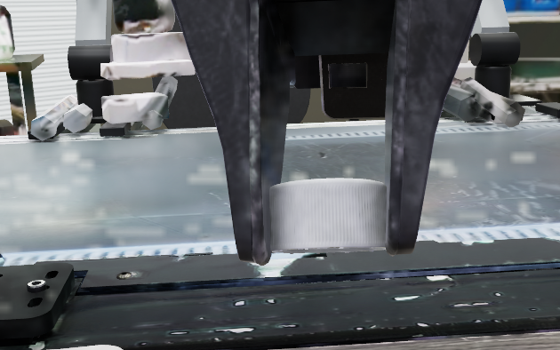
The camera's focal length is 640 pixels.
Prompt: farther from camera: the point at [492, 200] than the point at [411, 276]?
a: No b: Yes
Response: b

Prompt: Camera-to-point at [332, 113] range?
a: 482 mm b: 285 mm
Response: b

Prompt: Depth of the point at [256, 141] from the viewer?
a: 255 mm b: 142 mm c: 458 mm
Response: b

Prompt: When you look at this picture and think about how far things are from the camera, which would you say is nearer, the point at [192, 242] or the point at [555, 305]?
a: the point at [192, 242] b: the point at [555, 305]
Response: b

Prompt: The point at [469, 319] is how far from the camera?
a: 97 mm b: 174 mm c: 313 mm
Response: c

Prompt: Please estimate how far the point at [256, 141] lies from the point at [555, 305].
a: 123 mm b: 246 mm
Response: b

